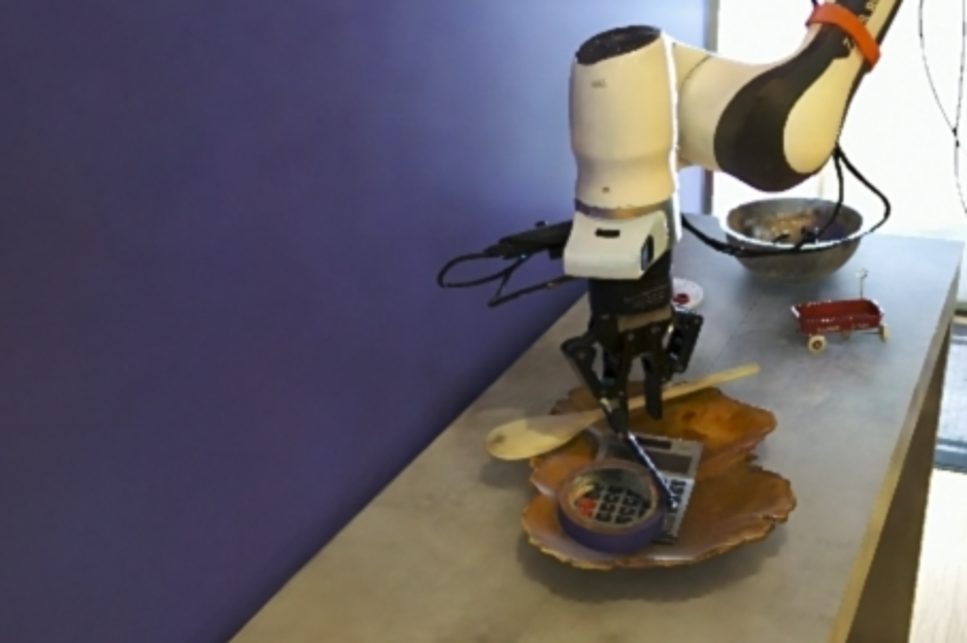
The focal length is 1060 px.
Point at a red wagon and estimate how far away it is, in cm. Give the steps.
Pixel: (863, 307)
Opposite edges: (800, 336), (875, 304)
Span in the image = √((875 - 800)² + (336 - 304)²) = 82 px
True span ≈ 9.5 cm
Depth = focal length × true span / span in the image = 1060 × 9.5 / 82 = 122.8 cm
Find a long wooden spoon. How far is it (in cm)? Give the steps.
Pixel: (514, 435)
Opposite edges: (483, 444), (587, 427)
Span in the image = √((587 - 483)² + (444 - 427)²) = 105 px
True span ≈ 10.2 cm
Depth = focal length × true span / span in the image = 1060 × 10.2 / 105 = 103.0 cm
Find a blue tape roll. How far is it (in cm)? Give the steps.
Pixel: (629, 533)
Opposite edges: (558, 505), (666, 505)
Span in the image = 666 - 558 = 108 px
True span ≈ 9.4 cm
Depth = focal length × true span / span in the image = 1060 × 9.4 / 108 = 92.3 cm
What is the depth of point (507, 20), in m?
1.163
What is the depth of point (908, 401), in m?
1.145
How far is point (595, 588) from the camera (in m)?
0.905
